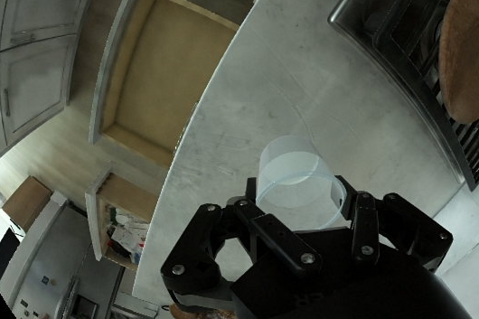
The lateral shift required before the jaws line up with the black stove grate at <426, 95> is 154 millimetres to the right.
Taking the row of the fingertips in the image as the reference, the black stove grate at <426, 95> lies above it.
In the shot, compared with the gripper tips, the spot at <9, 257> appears lower.
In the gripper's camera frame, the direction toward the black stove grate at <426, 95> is up.
